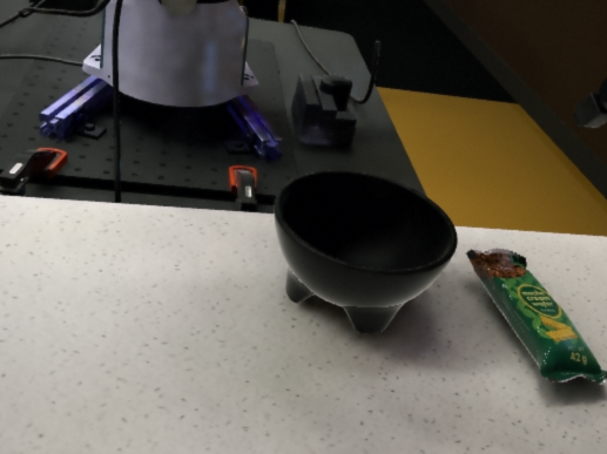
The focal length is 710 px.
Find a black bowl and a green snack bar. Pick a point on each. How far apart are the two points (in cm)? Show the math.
Black bowl: pixel (349, 235), depth: about 51.8 cm
Green snack bar: pixel (532, 299), depth: about 49.0 cm
Gap in the image plane: about 13.4 cm
Depth gap = 51.8 - 49.0 = 2.8 cm
Straight-line distance = sqrt(gap in the image plane^2 + depth gap^2) = sqrt(13.4^2 + 2.8^2) = 13.7 cm
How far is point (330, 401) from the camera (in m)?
0.41
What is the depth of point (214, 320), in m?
0.44
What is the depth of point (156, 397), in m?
0.38
